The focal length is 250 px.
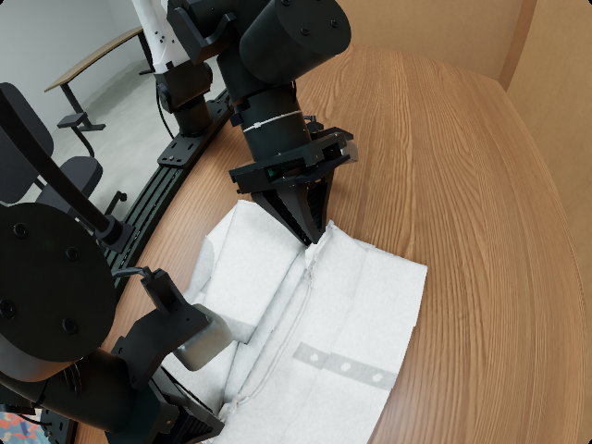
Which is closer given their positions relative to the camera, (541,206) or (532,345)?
(532,345)

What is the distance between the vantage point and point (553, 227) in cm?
28.9

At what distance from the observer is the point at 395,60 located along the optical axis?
2.056 ft

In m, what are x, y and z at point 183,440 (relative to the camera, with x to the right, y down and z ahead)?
(-0.086, 0.167, 0.128)

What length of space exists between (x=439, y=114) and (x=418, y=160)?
189 millimetres

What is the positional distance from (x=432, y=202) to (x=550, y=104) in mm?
469

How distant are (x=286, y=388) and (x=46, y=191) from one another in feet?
4.874

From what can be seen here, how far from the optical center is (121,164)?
1.620 metres

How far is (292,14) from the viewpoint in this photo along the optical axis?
0.110 metres

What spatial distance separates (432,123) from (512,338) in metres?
0.417

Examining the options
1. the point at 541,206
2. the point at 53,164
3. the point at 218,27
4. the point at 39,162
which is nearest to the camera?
the point at 218,27

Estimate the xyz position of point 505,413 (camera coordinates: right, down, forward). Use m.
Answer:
(0.253, 0.231, 0.165)

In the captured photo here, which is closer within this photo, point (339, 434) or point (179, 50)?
point (339, 434)

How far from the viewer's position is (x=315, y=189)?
247mm

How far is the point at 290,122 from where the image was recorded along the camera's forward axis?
0.645 feet

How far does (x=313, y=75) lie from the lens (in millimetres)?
570

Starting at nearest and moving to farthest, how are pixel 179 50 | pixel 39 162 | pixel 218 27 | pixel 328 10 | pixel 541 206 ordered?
pixel 328 10, pixel 218 27, pixel 39 162, pixel 179 50, pixel 541 206

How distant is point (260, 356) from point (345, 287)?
0.379ft

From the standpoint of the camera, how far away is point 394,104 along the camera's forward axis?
18.92 inches

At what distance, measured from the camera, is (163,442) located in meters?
0.098

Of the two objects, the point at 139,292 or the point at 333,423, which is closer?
the point at 333,423

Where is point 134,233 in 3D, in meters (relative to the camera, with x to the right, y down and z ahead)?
(-0.240, 0.017, 0.323)

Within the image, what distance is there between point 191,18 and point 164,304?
227mm
